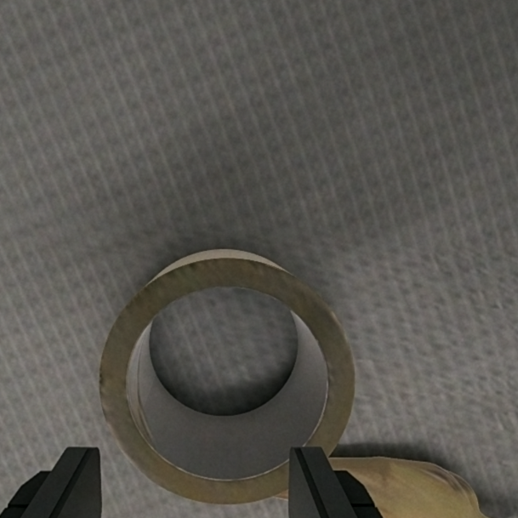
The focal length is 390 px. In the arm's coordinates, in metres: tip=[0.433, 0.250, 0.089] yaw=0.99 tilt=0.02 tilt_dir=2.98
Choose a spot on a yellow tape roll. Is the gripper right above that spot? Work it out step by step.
Yellow tape roll: pixel (258, 447)
Where the gripper would land: (204, 345)
Offset right in the image ≈ 0.024 m
Offset up in the image ≈ -0.035 m
Image right, in the arm's axes = (cos(yaw), sin(yaw)) = (cos(0.99), sin(0.99)) = (0.549, 0.836)
Image up, in the arm's axes = (-sin(yaw), cos(yaw)) = (-0.836, 0.549)
Move = offset right × image right + offset up × image up = 0.024 × (0.549, 0.836) + (-0.035) × (-0.836, 0.549) = (0.042, 0.001) m
Target = tip + move = (0.433, 0.250) + (0.042, 0.001) = (0.475, 0.251) m
Distance to move = √(0.042² + 0.001²) = 0.042 m
Lined up (within 0.02 m)? 0.042 ≥ 0.02, so no
